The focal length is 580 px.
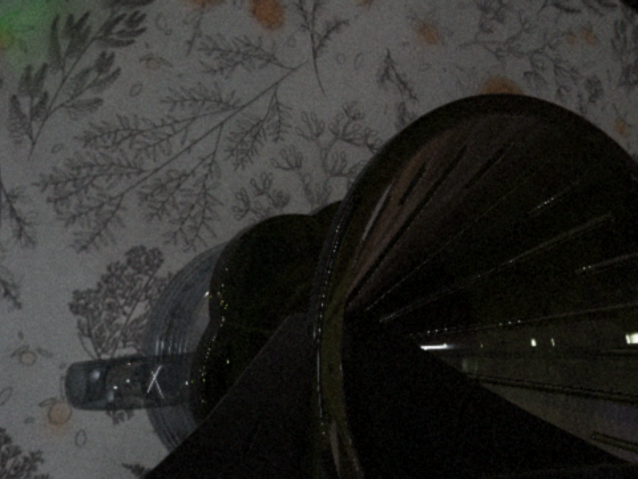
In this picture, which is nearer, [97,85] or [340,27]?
[97,85]

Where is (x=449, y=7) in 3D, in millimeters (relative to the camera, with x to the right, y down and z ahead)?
(82, -146, 371)

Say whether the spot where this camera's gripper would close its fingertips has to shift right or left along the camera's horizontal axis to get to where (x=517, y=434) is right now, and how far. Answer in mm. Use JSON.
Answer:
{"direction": "right", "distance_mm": 20}

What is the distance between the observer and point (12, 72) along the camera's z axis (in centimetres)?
24.7

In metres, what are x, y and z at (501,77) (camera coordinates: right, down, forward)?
(0.116, -0.103, 0.379)

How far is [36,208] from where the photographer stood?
241mm

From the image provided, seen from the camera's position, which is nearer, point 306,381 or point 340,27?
point 306,381

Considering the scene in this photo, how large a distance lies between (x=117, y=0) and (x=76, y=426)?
0.198m

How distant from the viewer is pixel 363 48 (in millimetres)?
335

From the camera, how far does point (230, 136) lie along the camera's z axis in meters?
0.288

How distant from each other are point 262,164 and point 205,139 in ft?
0.103

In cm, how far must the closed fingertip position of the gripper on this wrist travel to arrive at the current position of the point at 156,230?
17.3

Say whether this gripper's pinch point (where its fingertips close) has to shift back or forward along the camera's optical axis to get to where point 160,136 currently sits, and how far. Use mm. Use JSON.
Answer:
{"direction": "forward", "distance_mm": 163}

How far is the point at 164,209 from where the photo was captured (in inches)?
10.46

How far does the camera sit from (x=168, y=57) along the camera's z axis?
281 mm

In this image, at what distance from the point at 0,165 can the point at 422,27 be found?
0.251 metres

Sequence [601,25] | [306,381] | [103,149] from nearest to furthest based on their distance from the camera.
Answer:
[306,381] < [103,149] < [601,25]

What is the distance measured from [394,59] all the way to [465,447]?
31.2cm

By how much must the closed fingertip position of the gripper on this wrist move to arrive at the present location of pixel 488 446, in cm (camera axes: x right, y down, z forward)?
(1.6, 0.2, -4.9)

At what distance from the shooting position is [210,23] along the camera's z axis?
11.60 inches

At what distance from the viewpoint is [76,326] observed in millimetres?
239

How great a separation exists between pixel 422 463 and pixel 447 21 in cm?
34.9

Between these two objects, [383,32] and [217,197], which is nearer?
[217,197]

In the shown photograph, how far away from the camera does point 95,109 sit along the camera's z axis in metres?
0.260

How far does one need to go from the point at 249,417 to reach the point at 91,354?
198 millimetres

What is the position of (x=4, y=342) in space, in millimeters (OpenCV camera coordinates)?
(-127, 42, 226)

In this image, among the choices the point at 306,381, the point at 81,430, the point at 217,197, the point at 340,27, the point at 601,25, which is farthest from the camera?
the point at 601,25
